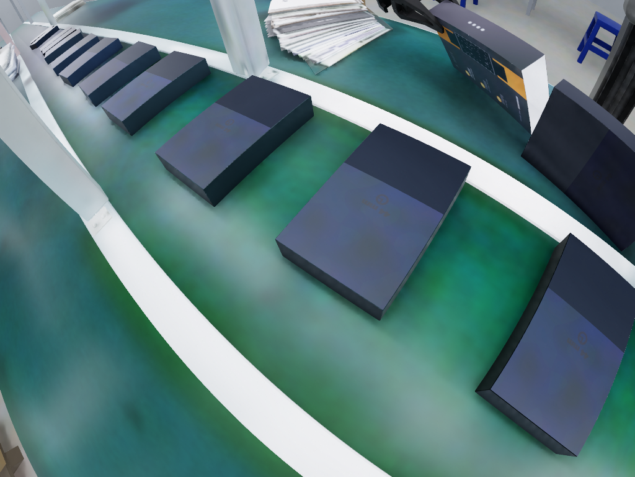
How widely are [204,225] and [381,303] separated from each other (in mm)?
200

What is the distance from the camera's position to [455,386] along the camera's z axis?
0.23m

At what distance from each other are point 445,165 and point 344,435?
257mm

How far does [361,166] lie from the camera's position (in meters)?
0.30

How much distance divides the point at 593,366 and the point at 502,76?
0.30 m

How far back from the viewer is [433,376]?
0.760ft

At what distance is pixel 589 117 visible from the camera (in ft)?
0.71

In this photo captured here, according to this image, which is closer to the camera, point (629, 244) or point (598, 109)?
point (598, 109)

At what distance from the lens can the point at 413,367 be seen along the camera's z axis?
0.779 ft

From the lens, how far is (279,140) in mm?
362

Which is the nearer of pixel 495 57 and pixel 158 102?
pixel 495 57

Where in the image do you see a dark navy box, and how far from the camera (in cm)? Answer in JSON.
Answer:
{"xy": [581, 313], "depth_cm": 20.4}

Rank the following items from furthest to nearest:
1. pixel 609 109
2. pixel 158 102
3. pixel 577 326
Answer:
pixel 609 109, pixel 158 102, pixel 577 326

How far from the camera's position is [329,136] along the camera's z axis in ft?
1.20

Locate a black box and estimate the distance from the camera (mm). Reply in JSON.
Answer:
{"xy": [599, 170], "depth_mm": 236}

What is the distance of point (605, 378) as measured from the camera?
0.569ft

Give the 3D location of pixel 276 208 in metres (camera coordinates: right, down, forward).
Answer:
(-0.042, -0.031, 0.325)

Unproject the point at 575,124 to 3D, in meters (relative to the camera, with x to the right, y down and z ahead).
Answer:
(0.258, -0.114, 0.235)

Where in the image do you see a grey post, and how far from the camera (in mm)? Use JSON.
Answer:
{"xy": [18, 126], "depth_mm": 209}

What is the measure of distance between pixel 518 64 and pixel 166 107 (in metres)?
0.48
